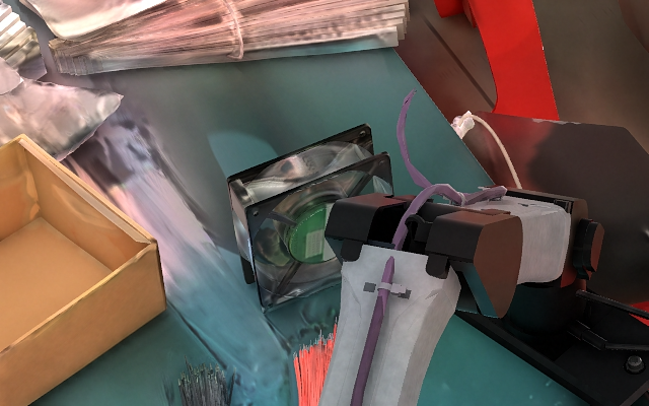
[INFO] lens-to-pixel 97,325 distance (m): 1.76
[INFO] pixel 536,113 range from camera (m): 2.78
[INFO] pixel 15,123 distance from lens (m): 1.94
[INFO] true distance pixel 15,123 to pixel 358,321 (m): 0.70
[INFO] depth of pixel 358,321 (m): 1.31
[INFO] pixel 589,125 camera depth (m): 2.18
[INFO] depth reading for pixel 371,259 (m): 1.32
